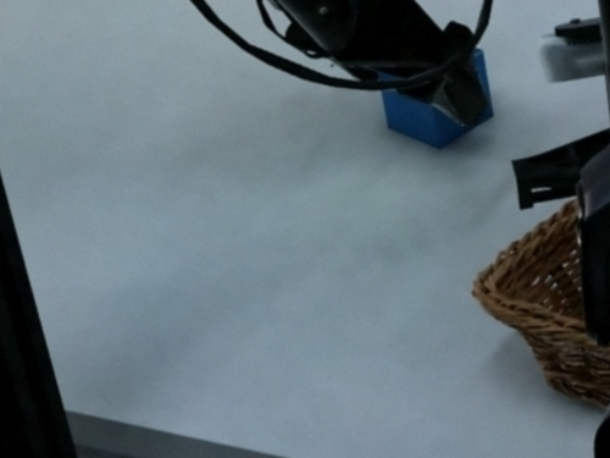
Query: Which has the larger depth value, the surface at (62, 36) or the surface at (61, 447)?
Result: the surface at (62, 36)
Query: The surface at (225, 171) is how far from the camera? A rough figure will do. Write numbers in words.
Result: one hundred sixty-three centimetres
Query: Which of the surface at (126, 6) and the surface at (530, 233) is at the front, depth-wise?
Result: the surface at (530, 233)
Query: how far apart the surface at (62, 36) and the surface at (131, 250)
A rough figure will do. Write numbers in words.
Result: thirty-one centimetres
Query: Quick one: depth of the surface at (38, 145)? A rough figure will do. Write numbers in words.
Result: one hundred seventy centimetres
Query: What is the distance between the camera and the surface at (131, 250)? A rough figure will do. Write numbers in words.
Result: one hundred fifty-seven centimetres
